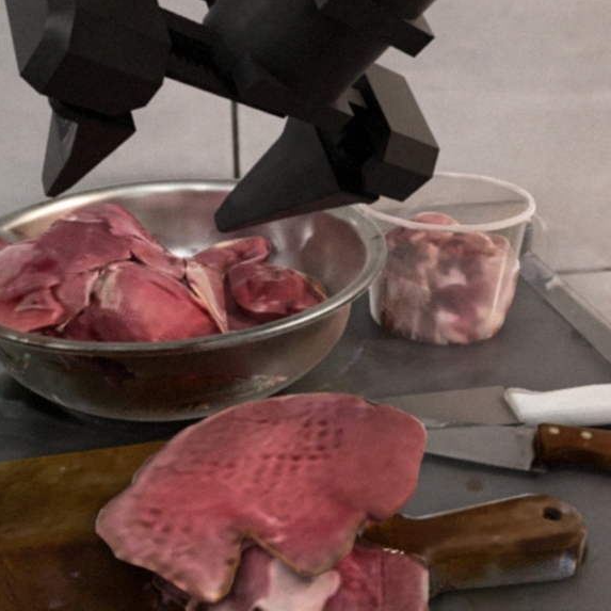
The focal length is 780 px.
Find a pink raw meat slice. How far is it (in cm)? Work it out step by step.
Location: (317, 494)
Edge pixels: (99, 534), (424, 452)
Apparent size = √((424 − 99)² + (534 − 452)²) = 335 px
True size ≈ 17.2 cm
Depth = focal length × true size ÷ apparent size = 780 × 17.2 ÷ 335 = 40.0 cm
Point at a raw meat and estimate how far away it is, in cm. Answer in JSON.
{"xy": [196, 277], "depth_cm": 60.0}
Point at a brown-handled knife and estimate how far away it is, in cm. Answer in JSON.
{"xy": [607, 451], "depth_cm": 49.8}
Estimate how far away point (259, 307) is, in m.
0.63
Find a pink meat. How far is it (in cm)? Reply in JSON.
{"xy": [503, 306], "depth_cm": 66.0}
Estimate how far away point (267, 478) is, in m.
0.41
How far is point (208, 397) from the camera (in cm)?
50.9
